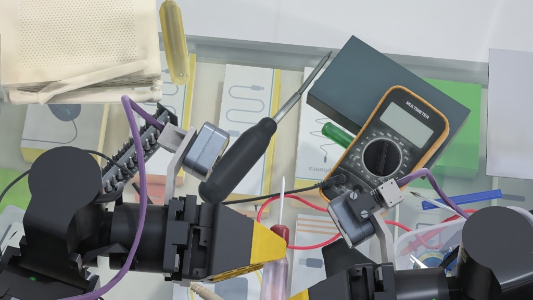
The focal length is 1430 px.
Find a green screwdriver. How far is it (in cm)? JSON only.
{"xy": [346, 140], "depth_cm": 149.1}
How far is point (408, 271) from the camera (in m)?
1.181
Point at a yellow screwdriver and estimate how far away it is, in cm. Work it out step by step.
Position in the image: (177, 55)
Opposite edges: (164, 44), (185, 40)
Apparent size = √((185 − 164)² + (44 − 40)²) = 21 px
Physical size ≈ 2.3 cm
Distance = focal length × physical size / apparent size = 1430 × 2.3 / 21 = 156.6 cm
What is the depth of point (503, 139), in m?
1.512
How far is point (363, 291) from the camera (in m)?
1.160
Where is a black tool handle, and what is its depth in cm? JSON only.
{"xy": [241, 162], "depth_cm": 145.7}
